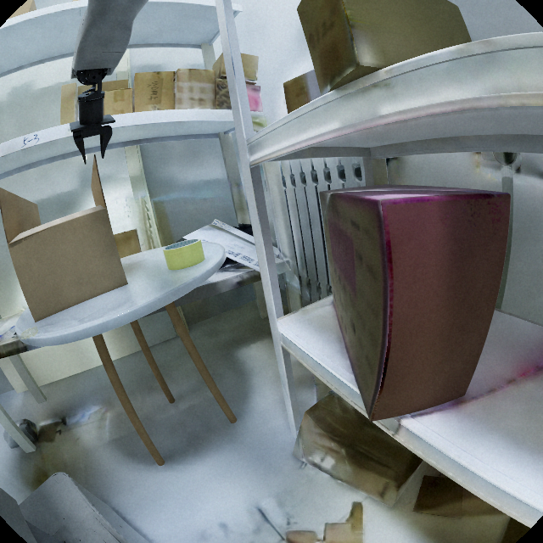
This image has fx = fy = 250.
The large cardboard box at [428, 281] sits 7.3 inches from the camera.
distance from the large cardboard box at [428, 281] to the brown cardboard box at [78, 254] is roughly 21.6 inches
Seen from the camera, the surface at [104, 254] lies at a depth of 16.7 inches.
